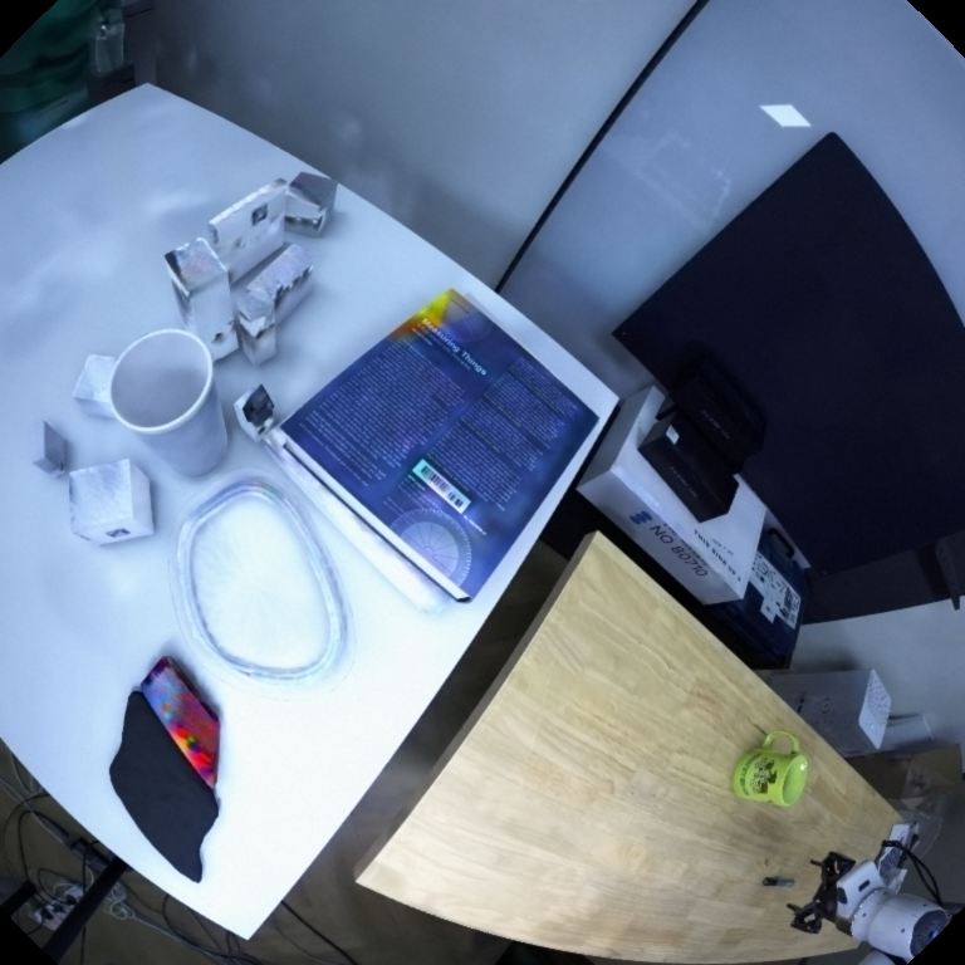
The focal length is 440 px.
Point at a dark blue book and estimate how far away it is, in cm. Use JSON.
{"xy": [395, 425], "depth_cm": 37.1}
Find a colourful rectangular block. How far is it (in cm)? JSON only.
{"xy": [186, 735], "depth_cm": 26.8}
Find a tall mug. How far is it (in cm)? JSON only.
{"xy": [176, 415], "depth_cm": 35.2}
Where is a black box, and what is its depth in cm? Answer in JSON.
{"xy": [681, 441], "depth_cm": 74.9}
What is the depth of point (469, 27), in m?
0.52
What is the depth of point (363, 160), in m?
0.89
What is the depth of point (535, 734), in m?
0.44
